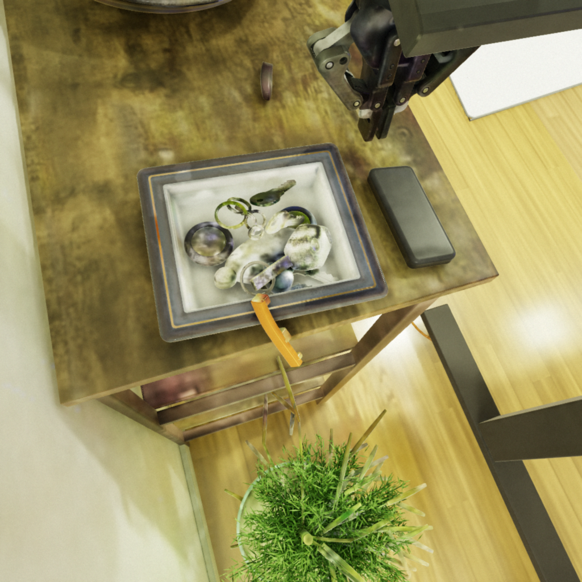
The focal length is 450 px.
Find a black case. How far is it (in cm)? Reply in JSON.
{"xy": [404, 209], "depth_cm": 37.2}
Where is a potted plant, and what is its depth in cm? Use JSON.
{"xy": [288, 531], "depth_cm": 62.0}
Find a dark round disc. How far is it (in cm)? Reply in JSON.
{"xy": [211, 245], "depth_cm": 34.1}
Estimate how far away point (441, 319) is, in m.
1.106
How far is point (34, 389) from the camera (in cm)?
27.6
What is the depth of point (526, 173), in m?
1.408
